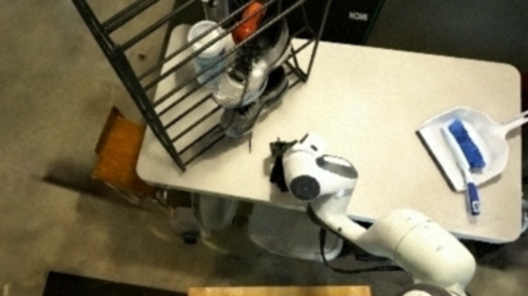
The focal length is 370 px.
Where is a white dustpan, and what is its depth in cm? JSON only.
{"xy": [493, 154], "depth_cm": 116.5}
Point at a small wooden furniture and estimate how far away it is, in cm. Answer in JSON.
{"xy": [125, 153], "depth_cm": 158.2}
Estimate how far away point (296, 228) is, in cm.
140.2
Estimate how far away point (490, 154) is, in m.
1.171
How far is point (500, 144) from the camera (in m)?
1.133
